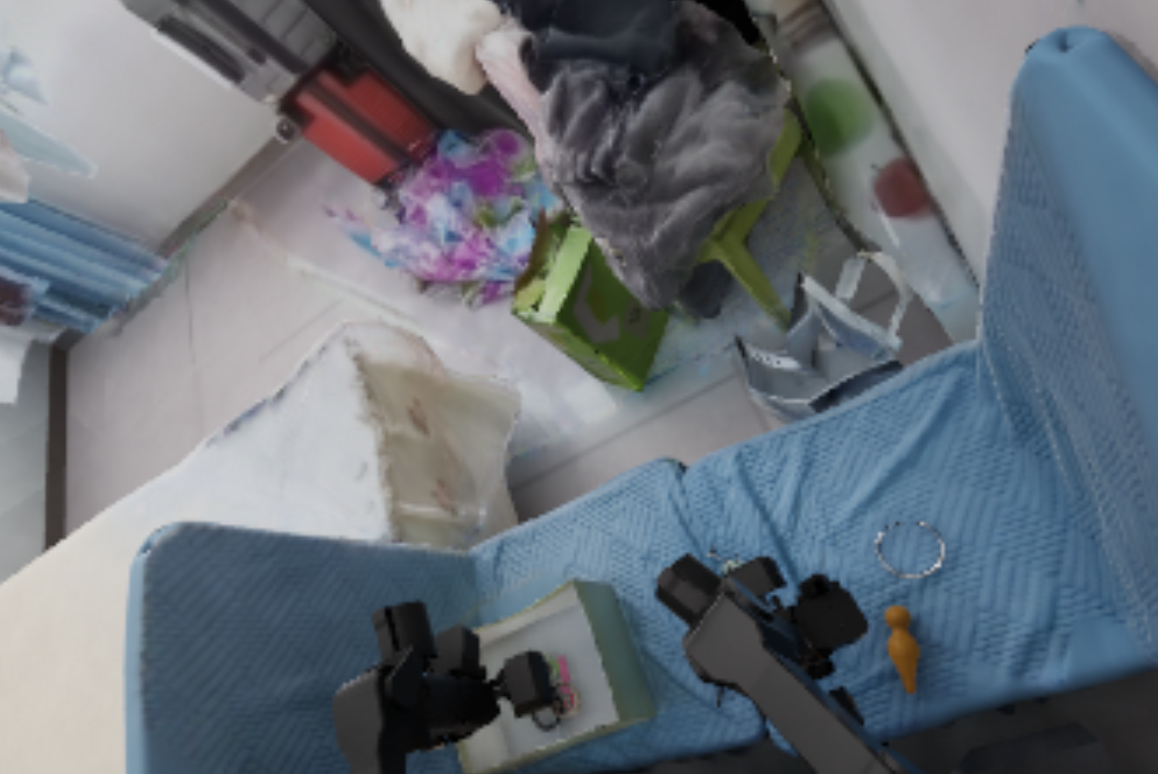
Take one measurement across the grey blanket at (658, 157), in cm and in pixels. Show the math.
Physical size ≈ 34.9 cm
Endpoints: (577, 222), (776, 65)
Size in the image = sqrt((776 - 577)^2 + (222 - 65)^2) = 253 px
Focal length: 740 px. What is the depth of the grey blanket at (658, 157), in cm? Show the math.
Depth = focal length * physical size / size in the image = 740 * 34.9 / 253 = 102.1 cm
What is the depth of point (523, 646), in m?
1.09
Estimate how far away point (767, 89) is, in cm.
95.4
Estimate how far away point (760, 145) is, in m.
0.94
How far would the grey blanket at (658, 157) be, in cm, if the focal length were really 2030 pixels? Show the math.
Depth = focal length * physical size / size in the image = 2030 * 34.9 / 253 = 280.0 cm
